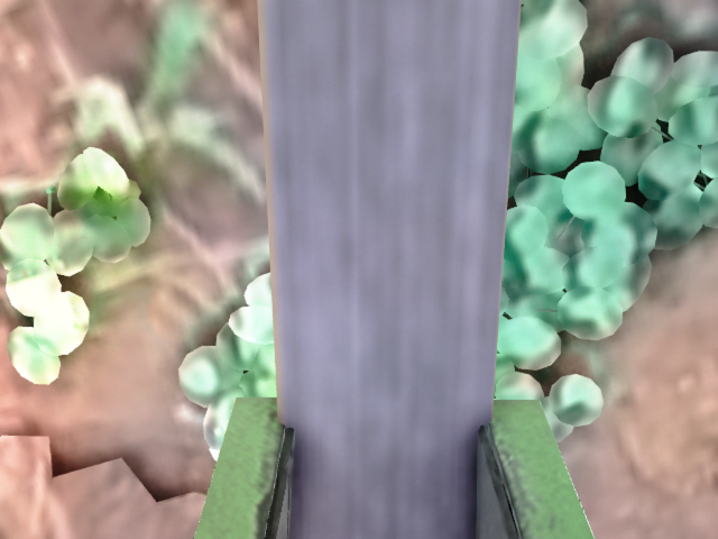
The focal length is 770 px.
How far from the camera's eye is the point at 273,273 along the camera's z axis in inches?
3.42

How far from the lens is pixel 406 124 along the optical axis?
8.1 cm

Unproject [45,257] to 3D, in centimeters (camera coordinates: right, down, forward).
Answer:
(-7.9, -0.3, 19.3)

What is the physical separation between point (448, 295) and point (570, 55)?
11.2cm

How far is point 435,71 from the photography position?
0.261 ft

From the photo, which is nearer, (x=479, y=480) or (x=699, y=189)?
(x=479, y=480)

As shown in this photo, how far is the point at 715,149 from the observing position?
0.19m

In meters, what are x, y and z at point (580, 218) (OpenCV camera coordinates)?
(0.054, -0.012, 0.188)

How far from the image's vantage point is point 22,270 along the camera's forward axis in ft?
0.63

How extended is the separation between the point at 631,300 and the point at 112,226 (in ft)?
0.43

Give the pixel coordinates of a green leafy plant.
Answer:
[582, 257]

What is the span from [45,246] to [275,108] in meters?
0.13

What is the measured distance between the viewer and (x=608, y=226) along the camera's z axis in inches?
7.43

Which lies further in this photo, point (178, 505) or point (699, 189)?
point (178, 505)

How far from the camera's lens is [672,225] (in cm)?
19.5

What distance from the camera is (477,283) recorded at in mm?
87

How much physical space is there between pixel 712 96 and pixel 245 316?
12.4cm
